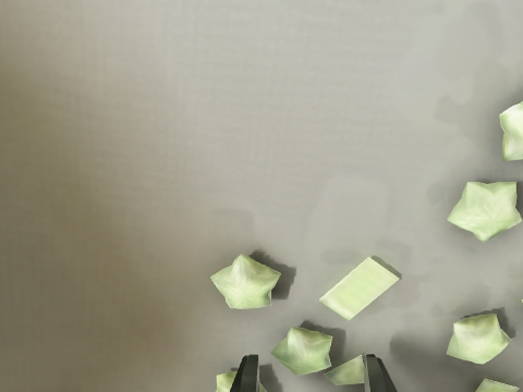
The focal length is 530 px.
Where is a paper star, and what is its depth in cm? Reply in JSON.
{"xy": [300, 345], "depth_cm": 13.0}
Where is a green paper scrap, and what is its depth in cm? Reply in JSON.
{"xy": [356, 290], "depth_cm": 12.8}
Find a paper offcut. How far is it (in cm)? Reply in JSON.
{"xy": [342, 376], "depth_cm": 14.2}
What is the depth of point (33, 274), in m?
0.130
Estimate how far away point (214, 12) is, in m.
0.101
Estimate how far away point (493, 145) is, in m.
0.113
